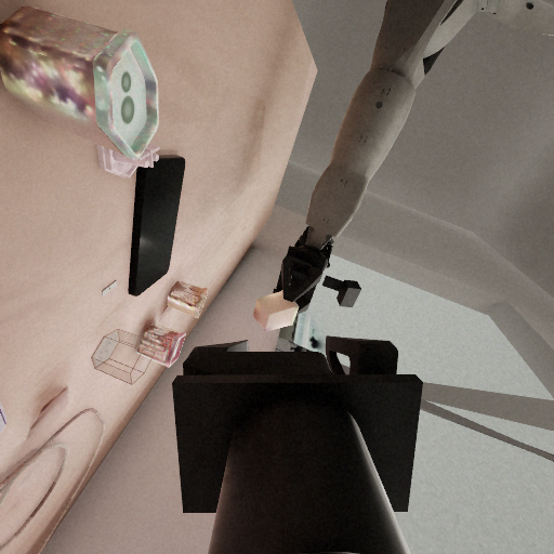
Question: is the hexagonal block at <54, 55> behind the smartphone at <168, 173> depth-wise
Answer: No.

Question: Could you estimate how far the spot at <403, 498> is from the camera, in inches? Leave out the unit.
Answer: 4.6

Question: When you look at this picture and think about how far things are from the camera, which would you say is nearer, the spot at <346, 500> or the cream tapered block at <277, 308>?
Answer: spot at <346, 500>

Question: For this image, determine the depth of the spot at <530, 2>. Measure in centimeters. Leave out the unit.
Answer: 36.4

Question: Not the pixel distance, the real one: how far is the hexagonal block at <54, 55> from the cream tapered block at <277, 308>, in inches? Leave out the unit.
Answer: 11.9

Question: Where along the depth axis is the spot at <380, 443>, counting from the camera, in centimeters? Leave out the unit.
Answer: 11.1

